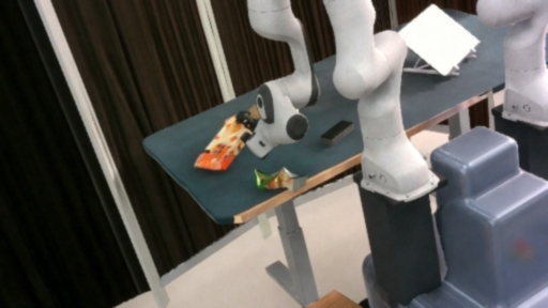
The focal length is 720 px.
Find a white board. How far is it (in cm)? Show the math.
Location: (435, 24)
Edges: (413, 18), (462, 59)
Apparent span = √((462 - 413)² + (59 - 18)²) = 64 px
Real span ≈ 22.4 cm
Depth = focal length · real span / apparent span = 720 · 22.4 / 64 = 252.0 cm
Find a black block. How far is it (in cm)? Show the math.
Location: (347, 128)
Edges: (323, 143), (351, 121)
Apparent span = √((351 - 323)² + (143 - 121)²) = 36 px
Real span ≈ 11.8 cm
Depth = focal length · real span / apparent span = 720 · 11.8 / 36 = 236.0 cm
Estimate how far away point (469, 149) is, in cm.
196.9
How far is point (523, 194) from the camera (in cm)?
192.3
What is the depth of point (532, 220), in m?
1.93
